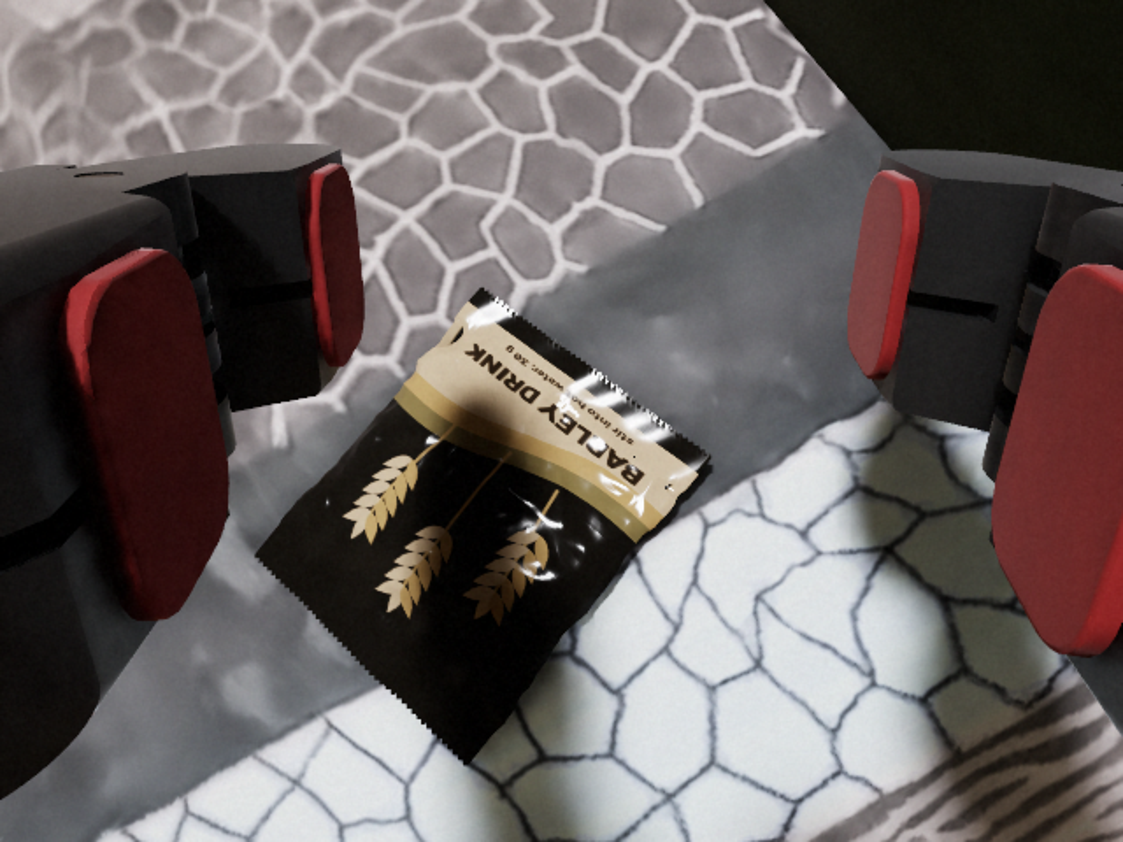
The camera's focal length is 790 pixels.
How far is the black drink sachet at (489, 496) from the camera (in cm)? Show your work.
True size: about 12.1 cm
Endpoints: (359, 664), (591, 367)
Apparent size = sqrt((591 - 359)^2 + (664 - 367)^2) = 377 px
Distance = focal length * true size / apparent size = 790 * 12.1 / 377 = 25.4 cm
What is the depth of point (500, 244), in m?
0.293
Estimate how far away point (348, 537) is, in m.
0.261
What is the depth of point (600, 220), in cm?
28.9
